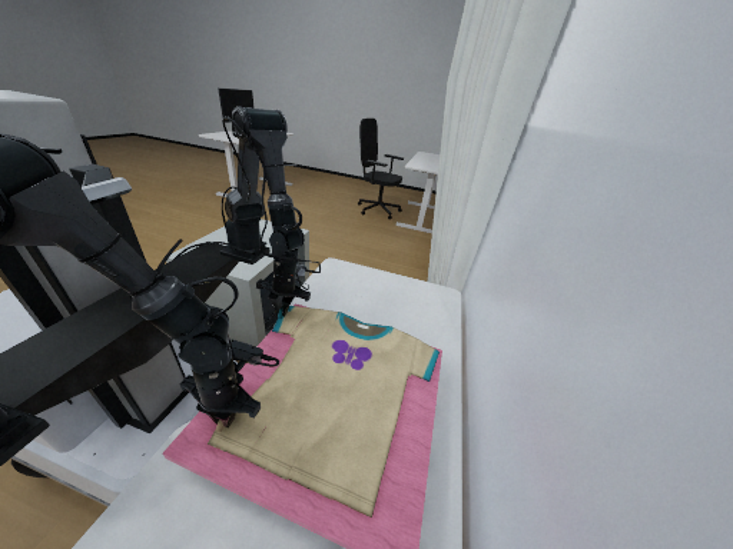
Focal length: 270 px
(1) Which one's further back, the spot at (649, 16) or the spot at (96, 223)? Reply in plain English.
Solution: In terms of distance to the camera, between the spot at (649, 16) and the spot at (96, 223) the larger belongs to the spot at (649, 16).
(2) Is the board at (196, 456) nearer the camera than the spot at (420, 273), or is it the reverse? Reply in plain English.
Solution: When the board at (196, 456) and the spot at (420, 273) are compared by distance to the camera, the closer is the board at (196, 456).
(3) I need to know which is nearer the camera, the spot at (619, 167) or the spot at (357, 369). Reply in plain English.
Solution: Looking at the spot at (619, 167) and the spot at (357, 369), the camera sits closer to the spot at (619, 167).
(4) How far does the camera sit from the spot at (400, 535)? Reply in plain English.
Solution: The spot at (400, 535) is at a depth of 42.3 cm.
